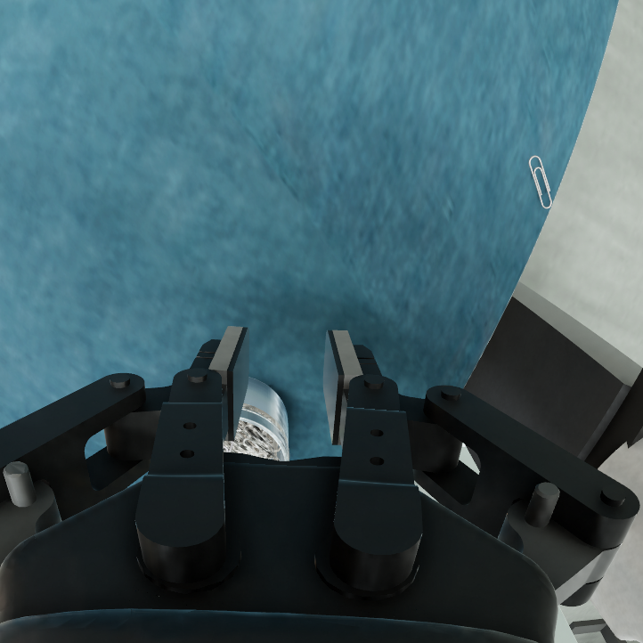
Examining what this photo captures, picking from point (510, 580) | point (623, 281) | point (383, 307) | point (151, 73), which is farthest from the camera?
point (623, 281)

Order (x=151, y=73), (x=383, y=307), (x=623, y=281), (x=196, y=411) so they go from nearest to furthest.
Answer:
(x=196, y=411), (x=151, y=73), (x=383, y=307), (x=623, y=281)

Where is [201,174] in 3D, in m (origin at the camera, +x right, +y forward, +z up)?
(-0.055, 0.204, 0.067)

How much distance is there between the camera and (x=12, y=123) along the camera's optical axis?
0.184 metres

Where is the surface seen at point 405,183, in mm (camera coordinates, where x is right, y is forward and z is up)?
(40, 213, 64)

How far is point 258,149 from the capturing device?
0.662 feet

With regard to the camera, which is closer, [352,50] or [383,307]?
[352,50]

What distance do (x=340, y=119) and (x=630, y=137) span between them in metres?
1.106

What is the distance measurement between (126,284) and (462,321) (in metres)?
0.173

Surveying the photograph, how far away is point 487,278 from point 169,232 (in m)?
0.161

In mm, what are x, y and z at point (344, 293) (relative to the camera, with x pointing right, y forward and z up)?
(11, 231, 14)

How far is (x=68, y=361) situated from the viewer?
233 mm

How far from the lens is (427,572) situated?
0.200 ft

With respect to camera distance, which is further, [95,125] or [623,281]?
[623,281]

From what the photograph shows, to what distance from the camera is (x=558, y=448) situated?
8.9cm

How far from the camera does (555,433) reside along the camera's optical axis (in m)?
0.323

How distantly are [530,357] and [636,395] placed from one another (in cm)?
12.2

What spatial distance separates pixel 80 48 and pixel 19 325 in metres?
0.150

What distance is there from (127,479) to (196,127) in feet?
0.512

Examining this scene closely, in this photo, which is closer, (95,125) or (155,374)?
(95,125)

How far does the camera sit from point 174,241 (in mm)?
214

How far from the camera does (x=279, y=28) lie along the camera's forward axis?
182 millimetres

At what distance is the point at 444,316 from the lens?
0.788 ft
